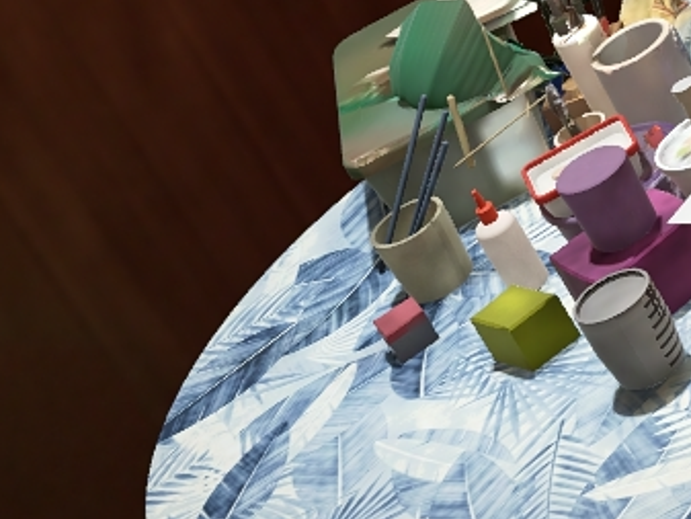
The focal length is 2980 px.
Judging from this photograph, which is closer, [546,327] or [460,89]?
[546,327]

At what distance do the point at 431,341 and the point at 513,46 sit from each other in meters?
0.367

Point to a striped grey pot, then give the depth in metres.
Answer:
(620, 314), 2.985 metres

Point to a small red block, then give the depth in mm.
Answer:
[396,327], 3352 mm

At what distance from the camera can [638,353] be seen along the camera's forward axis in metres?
3.006

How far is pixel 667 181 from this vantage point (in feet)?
10.636

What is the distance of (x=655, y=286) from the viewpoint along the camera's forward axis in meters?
3.122

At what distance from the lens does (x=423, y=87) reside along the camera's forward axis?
350.6 cm

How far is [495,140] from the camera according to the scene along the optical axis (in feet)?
11.522

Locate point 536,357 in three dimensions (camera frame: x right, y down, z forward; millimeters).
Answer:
(205, 106, 3190)

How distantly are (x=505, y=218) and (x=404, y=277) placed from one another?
0.180 m

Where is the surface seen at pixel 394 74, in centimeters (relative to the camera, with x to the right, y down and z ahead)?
(5.9, -22.1, 356.5)

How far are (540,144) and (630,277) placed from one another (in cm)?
51.6

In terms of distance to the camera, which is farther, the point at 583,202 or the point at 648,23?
the point at 648,23

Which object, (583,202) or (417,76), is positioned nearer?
(583,202)

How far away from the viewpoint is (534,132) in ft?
11.559

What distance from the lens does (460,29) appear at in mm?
3450

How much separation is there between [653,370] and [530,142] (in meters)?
0.570

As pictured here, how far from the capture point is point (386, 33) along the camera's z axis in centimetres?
379.4
